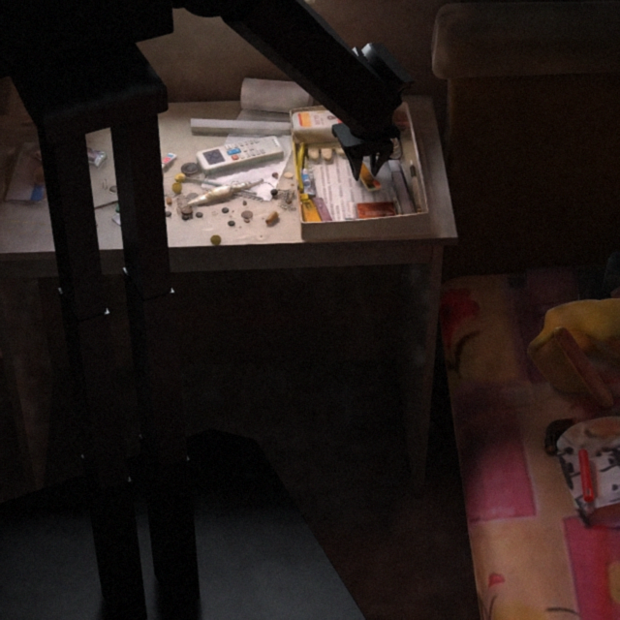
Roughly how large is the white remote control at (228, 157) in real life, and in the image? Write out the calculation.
True size: about 15.0 cm
Endpoints: (199, 164), (280, 145)
Apparent size = sqrt((280 - 199)^2 + (164 - 145)^2) = 83 px
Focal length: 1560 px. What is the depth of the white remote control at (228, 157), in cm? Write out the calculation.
Depth = focal length * true size / apparent size = 1560 * 15.0 / 83 = 281.9 cm
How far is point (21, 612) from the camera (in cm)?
258.1
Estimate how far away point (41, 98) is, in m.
1.86
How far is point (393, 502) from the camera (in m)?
3.08
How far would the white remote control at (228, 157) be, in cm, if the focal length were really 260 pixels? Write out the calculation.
Depth = focal length * true size / apparent size = 260 * 15.0 / 83 = 47.0 cm
